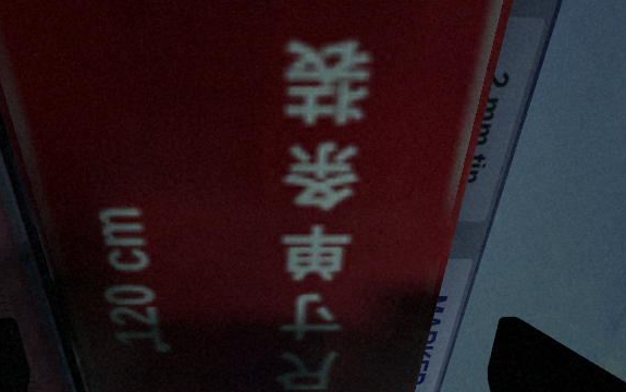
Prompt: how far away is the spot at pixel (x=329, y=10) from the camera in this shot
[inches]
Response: 2.9 inches

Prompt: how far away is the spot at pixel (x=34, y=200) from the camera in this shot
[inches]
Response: 3.5 inches

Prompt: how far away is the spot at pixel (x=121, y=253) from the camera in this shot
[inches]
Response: 3.7 inches

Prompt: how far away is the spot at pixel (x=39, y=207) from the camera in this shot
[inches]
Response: 3.5 inches

